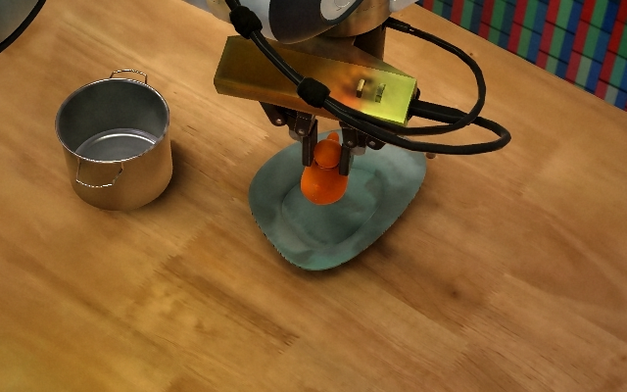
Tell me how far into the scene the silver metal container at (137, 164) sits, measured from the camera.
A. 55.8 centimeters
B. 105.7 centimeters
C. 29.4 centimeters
B
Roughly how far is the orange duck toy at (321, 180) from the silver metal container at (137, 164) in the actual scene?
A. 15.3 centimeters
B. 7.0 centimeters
A
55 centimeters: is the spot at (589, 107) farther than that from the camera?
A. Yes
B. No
A
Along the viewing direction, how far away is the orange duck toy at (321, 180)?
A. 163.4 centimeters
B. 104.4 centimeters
B
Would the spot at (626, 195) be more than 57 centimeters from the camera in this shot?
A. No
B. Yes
B
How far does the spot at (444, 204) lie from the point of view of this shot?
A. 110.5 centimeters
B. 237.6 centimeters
A
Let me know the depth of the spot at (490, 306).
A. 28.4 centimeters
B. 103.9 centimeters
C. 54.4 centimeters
B
